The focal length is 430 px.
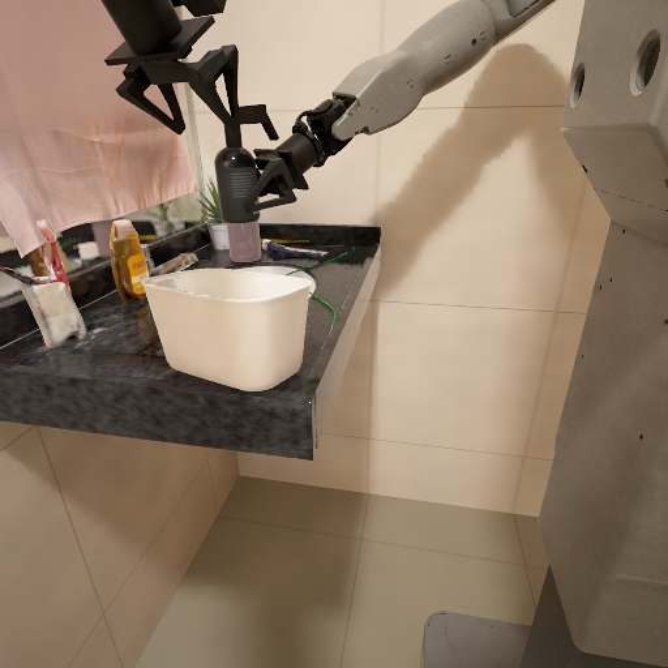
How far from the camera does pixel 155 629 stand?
3.693 feet

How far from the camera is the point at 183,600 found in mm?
1195

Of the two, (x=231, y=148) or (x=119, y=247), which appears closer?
(x=231, y=148)

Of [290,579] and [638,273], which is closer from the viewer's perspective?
[638,273]

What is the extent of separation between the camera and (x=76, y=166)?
2.439 ft

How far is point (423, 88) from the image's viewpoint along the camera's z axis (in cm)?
73.0

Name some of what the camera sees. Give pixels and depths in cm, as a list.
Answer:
- potted green plant (219, 227): 111.3 cm
- white plastic bucket (212, 304): 44.4 cm
- amber shampoo bottle (129, 248): 75.0 cm
- white toothbrush cup (67, 322): 61.6 cm

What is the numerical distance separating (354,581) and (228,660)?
376 mm

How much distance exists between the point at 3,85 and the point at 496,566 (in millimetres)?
1555

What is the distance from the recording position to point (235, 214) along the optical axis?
647 mm

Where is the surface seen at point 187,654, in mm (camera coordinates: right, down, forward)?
(-363, 791, 1071)

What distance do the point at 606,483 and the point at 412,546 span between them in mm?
1099

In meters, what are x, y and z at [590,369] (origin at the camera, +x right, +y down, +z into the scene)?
(0.257, 0.036, 0.434)

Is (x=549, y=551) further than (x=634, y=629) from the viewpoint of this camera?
Yes

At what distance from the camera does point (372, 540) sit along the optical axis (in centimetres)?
136.8

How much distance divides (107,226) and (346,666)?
1131 mm

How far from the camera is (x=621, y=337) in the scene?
0.38m

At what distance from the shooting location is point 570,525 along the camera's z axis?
0.46 metres
